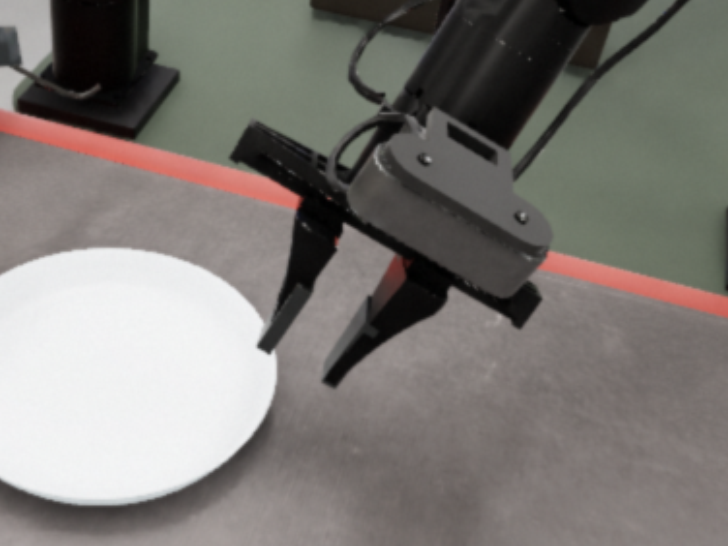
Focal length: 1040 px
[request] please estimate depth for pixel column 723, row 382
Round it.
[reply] approx. 26 inches
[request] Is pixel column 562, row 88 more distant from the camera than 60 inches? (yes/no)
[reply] no
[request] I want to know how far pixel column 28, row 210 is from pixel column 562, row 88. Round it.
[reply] approx. 22 inches
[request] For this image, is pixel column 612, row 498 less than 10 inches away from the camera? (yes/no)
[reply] no
